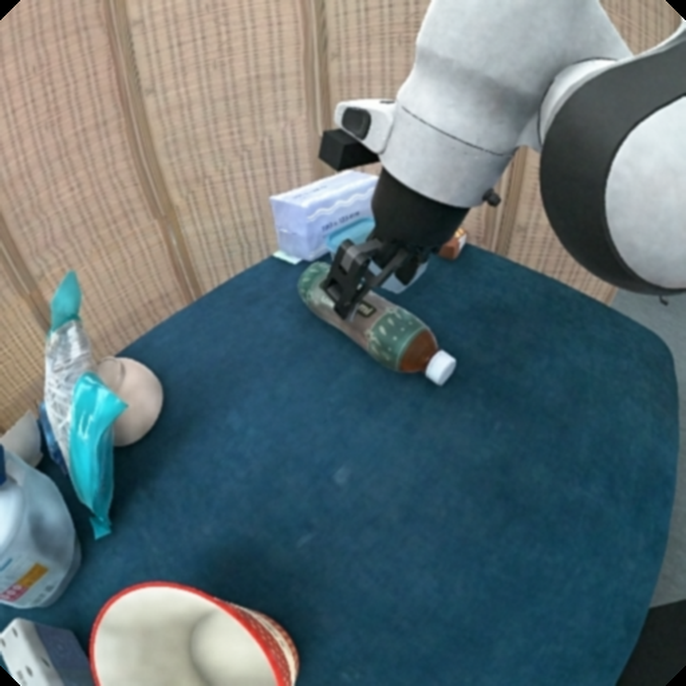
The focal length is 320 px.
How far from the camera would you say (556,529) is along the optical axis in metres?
0.212

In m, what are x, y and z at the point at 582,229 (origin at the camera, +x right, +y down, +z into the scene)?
(0.086, -0.041, 0.090)

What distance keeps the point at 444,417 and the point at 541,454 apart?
111mm

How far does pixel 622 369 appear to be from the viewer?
0.330m

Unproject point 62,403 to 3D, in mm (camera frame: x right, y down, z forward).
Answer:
(-243, 53, 204)

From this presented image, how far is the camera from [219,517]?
24.5cm

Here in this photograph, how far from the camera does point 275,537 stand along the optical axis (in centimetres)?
23.3

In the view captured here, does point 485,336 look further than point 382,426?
Yes

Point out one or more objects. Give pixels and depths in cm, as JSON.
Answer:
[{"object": "clear plastic bag", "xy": [81, 444], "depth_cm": 19.4}]

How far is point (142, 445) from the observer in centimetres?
29.5

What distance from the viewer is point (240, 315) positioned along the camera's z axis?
17.39 inches

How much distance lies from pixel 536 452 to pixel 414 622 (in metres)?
0.196

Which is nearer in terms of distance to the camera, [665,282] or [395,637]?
[665,282]

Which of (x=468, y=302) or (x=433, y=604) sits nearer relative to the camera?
(x=433, y=604)

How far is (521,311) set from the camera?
42.1cm

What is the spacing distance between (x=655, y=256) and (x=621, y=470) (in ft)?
0.993

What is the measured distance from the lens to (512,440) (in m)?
0.284

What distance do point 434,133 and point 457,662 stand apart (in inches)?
14.15
